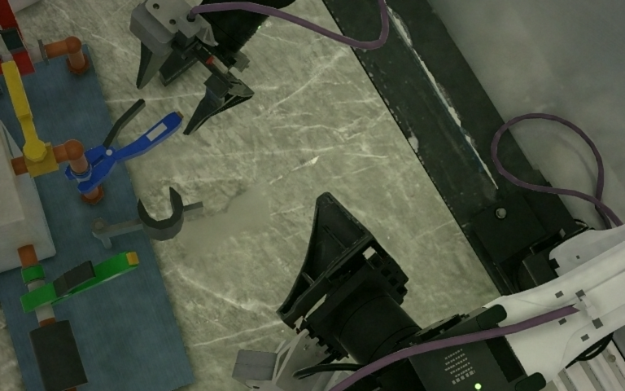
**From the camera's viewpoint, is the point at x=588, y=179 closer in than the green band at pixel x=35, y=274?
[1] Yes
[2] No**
2

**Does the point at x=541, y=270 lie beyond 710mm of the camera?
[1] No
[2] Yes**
2

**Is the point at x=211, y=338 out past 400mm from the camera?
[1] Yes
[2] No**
1

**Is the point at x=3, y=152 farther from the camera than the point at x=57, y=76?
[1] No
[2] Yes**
1

